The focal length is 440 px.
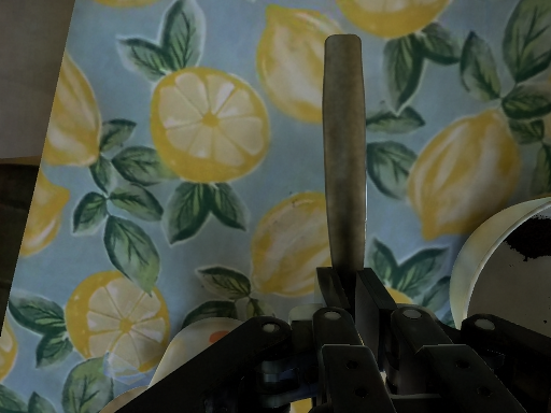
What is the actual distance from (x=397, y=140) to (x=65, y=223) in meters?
0.230

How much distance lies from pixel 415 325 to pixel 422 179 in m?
0.189

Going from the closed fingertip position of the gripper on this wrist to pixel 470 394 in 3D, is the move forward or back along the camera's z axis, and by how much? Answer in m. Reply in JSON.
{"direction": "back", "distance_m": 0.085}

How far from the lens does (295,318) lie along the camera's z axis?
0.133m

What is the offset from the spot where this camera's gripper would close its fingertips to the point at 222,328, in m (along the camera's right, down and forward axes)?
(-0.062, 0.049, 0.117)

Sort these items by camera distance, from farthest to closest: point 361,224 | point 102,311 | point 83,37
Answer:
point 102,311 → point 83,37 → point 361,224

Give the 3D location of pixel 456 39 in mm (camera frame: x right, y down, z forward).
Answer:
(115, -106, 276)

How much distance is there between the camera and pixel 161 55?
27.7cm

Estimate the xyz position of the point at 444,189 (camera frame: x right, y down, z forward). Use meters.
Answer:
(0.113, -0.011, 0.292)

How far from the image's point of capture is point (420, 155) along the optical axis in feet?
0.945

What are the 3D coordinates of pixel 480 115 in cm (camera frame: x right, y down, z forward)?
(13.3, -5.9, 28.4)

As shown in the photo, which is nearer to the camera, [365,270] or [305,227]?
[365,270]

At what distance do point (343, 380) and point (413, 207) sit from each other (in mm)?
223

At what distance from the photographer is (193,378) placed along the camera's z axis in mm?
96

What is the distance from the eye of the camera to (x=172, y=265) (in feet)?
0.985

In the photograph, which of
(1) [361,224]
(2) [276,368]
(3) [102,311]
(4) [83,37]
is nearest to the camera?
(2) [276,368]

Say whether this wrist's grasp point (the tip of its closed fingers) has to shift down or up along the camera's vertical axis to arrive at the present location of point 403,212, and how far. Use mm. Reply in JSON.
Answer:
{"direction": "up", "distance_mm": 27}

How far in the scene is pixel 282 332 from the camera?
0.115m

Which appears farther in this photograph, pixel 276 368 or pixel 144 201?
pixel 144 201

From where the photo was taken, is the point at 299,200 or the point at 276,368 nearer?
the point at 276,368

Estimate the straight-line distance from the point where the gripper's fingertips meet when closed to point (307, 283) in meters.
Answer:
0.136

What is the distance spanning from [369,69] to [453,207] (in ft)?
0.353

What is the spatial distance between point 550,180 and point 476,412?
0.259m

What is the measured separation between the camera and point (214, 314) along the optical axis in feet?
1.005

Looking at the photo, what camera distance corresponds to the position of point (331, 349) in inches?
3.90

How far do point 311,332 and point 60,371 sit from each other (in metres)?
0.263

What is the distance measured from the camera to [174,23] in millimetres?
274
